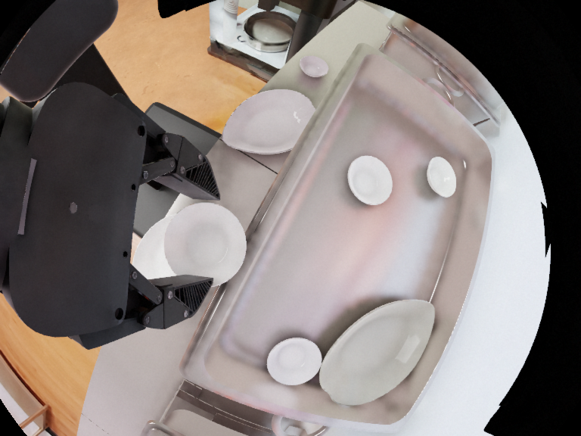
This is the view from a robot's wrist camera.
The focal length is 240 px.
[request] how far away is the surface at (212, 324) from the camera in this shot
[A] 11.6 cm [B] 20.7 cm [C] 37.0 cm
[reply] [B]
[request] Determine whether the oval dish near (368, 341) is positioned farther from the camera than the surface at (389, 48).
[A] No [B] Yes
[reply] [A]
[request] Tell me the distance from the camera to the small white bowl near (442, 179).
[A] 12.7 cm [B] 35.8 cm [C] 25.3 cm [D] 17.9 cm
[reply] [B]
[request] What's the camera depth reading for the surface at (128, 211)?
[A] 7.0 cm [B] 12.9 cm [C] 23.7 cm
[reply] [A]
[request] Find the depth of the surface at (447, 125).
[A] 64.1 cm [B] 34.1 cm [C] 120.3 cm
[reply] [B]
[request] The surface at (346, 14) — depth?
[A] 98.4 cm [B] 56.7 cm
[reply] [B]
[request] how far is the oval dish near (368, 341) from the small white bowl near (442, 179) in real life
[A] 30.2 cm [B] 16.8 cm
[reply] [A]
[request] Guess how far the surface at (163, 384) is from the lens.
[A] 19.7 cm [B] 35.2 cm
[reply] [B]
